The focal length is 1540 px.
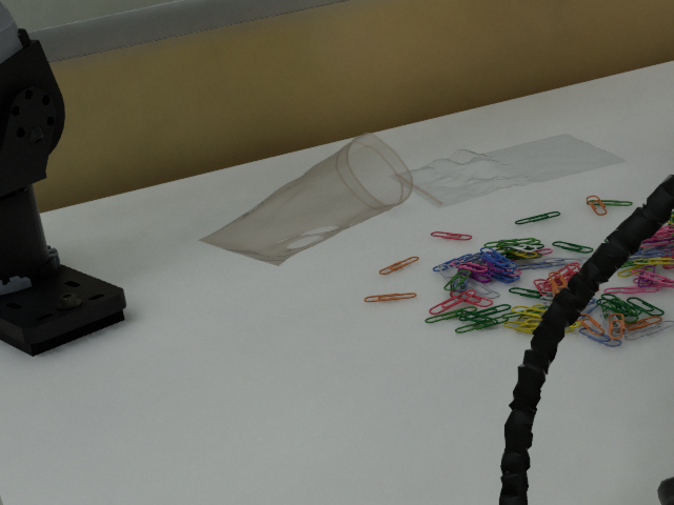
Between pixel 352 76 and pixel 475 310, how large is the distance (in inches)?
16.64

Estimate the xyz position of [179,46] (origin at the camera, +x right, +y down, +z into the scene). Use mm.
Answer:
(-121, -159, 1189)

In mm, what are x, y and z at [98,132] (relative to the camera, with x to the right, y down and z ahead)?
(-183, -93, 1186)

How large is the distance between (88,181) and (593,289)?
2.438 ft

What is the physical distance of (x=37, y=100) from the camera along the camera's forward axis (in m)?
0.937

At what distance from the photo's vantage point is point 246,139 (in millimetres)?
1228

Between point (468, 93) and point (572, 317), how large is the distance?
0.786m

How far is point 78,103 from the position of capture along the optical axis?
3.853 feet

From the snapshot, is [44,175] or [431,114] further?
[431,114]

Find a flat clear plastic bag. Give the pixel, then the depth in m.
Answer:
(462,173), 1.104 m

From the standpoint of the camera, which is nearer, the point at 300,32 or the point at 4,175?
the point at 4,175

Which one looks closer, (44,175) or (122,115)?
(44,175)

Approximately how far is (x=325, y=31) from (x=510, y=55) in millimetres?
165

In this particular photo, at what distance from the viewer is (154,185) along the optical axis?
1212 millimetres

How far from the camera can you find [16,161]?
36.61 inches

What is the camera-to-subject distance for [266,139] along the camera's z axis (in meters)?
1.233

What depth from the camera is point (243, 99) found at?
47.94 inches

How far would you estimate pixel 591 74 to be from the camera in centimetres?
131.6
